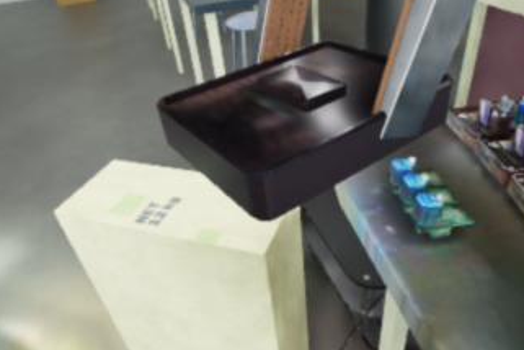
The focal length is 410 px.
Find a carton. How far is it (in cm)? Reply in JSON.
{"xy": [247, 329], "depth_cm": 79.4}
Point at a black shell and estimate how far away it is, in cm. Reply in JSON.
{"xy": [322, 136], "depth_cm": 13.3}
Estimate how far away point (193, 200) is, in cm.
76.3
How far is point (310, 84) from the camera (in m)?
0.156
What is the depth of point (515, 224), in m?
0.376
